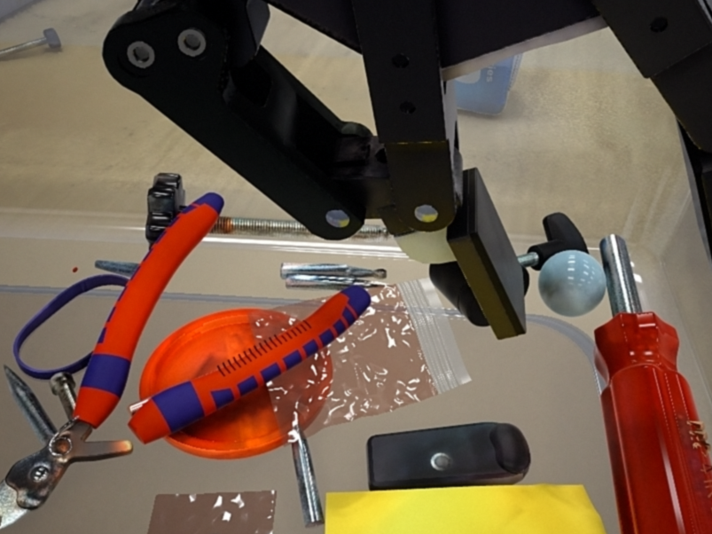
Operator: How distant is the clear plastic packet at pixel [408, 353] from the side cutter at pixel [110, 385]?
A: 0.096 m B: 0.201 m
Robot: A
Operator: How distant is the long thumb screw at pixel [169, 203] from the black rounded block at pixel [407, 461]?
A: 0.066 m B: 0.129 m
Robot: B
Operator: How distant is the pale blue ball at pixel [564, 287] from pixel [683, 420]?
A: 0.045 m B: 0.103 m C: 0.068 m
Robot: C
Operator: How distant is pixel [339, 190] from pixel [246, 435]?
A: 0.160 m B: 0.075 m C: 0.109 m D: 0.235 m
Robot: C
